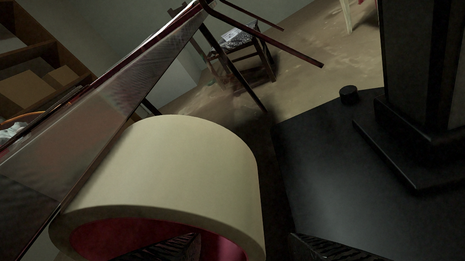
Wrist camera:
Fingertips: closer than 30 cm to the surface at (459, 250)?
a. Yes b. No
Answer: b
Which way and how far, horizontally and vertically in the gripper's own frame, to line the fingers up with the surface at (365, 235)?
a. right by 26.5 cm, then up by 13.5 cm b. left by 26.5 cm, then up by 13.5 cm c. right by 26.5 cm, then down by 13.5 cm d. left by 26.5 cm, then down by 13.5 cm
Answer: c
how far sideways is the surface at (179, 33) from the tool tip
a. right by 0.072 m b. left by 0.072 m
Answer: b
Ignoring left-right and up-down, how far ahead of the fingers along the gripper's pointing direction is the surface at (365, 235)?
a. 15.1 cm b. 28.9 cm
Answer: b
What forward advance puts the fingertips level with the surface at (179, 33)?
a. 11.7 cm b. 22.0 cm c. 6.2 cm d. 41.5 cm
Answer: a
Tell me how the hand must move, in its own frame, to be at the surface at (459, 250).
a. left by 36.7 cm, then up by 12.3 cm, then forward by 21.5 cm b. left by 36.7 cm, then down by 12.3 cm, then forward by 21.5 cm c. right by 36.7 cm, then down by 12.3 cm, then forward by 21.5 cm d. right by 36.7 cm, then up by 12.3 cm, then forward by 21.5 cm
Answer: c
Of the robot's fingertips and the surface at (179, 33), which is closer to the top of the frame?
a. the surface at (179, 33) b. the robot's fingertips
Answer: a
